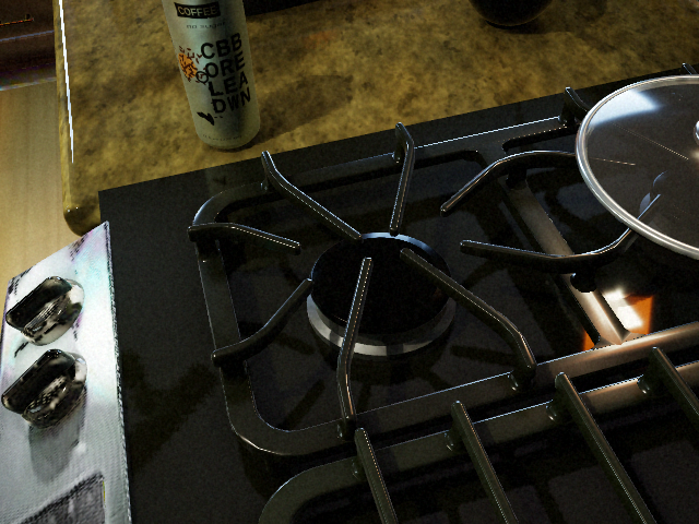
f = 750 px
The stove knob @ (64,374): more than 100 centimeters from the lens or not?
nope
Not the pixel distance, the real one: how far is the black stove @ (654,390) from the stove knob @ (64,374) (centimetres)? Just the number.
35.2
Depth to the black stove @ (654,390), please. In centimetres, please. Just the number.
40.5
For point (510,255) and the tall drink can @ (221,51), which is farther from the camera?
tall drink can @ (221,51)
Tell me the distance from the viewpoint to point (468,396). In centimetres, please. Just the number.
41.2
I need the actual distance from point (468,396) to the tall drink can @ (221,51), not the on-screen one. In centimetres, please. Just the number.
31.6
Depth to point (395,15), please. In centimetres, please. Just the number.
76.7
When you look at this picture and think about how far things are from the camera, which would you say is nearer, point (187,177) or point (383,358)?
point (383,358)
